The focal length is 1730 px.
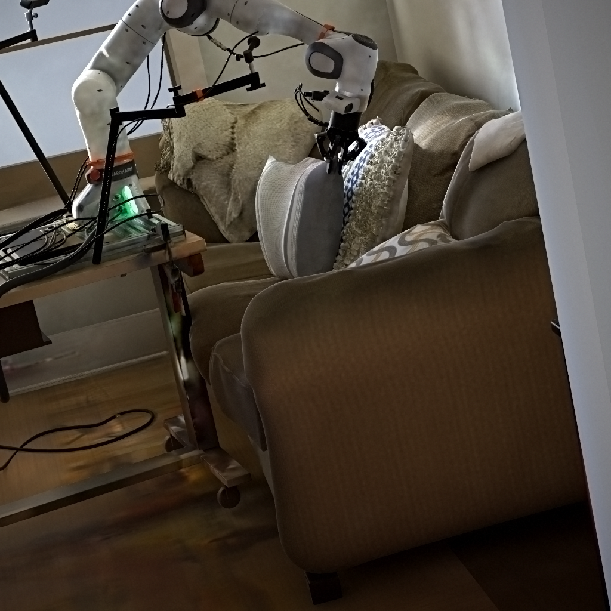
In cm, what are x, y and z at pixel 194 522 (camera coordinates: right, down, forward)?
(-29.2, 56.9, 455.0)

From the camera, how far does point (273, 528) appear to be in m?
4.40

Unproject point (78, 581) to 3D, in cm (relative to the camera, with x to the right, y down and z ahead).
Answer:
(-56.8, 69.0, 433.9)

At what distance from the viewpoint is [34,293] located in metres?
4.24

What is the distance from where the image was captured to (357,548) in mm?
3889

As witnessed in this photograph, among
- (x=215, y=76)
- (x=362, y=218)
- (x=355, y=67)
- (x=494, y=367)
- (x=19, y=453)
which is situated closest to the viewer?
(x=494, y=367)

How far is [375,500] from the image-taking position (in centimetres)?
386.5

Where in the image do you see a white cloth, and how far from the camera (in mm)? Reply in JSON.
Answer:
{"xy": [493, 137], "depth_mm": 4131}

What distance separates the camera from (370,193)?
450.8cm

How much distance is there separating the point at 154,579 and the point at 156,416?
1.24 metres

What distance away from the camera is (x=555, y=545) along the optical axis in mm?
3967

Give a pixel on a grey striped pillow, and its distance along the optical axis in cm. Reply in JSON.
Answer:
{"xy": [304, 238], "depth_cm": 441.0}

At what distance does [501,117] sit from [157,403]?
1796 millimetres

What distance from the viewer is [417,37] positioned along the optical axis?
18.469 feet

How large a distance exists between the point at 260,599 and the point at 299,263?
0.89 metres

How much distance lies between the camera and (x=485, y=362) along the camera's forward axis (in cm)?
382.6

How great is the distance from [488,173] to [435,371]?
1.825ft

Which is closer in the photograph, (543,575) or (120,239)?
(543,575)

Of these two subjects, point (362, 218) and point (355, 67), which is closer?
point (355, 67)
